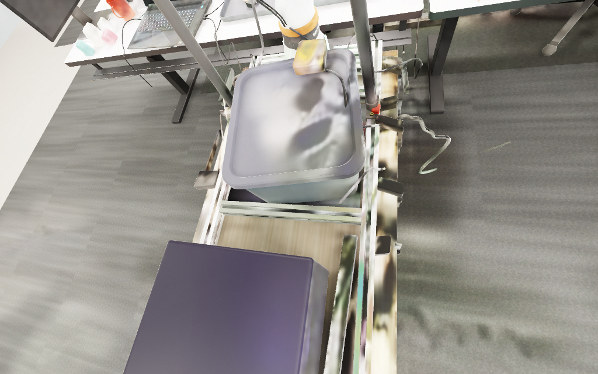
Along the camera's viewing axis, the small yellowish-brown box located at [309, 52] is 0.7 m out.
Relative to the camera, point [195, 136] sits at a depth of 1.9 m.
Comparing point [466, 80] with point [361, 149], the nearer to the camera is point [361, 149].
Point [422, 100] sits 1.5 m from the camera.
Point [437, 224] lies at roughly 1.3 m from the camera.
